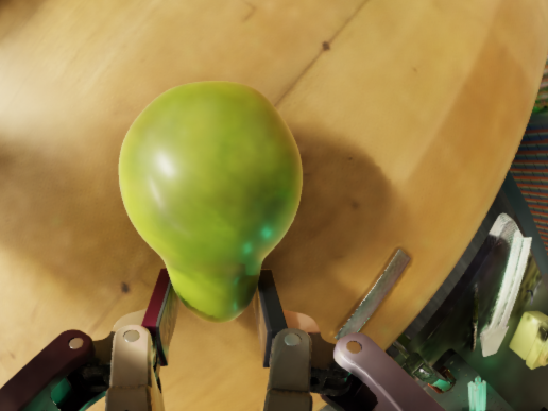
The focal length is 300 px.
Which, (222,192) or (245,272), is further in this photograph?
(245,272)

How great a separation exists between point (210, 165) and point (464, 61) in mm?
176

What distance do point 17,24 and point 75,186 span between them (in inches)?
4.38

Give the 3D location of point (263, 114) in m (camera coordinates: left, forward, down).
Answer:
(0.003, 0.083, -0.026)

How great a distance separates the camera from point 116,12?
0.116 metres

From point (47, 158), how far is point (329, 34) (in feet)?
0.524

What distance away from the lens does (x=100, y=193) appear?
0.419 ft

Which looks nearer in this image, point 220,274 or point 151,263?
point 220,274

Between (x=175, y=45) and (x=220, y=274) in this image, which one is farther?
(x=175, y=45)

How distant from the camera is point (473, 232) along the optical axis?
0.530 ft

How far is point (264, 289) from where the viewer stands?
0.114 metres

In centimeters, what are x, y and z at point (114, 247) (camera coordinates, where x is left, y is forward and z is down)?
(7.8, 13.2, 2.2)

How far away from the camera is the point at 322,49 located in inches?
5.30

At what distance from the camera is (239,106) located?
7.8 cm

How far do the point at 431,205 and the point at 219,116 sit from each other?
0.433 ft

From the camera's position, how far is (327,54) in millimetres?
135

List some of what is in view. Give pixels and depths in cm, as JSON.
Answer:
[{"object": "small flat strip", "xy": [357, 324], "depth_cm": 15.2}, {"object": "white arrow-shaped bracket", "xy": [494, 327], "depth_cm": 29.8}, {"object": "green avocado", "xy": [185, 191], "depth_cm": 7.2}, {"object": "emergency stop button", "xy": [530, 331], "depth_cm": 28.4}]

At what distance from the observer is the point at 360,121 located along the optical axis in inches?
5.58
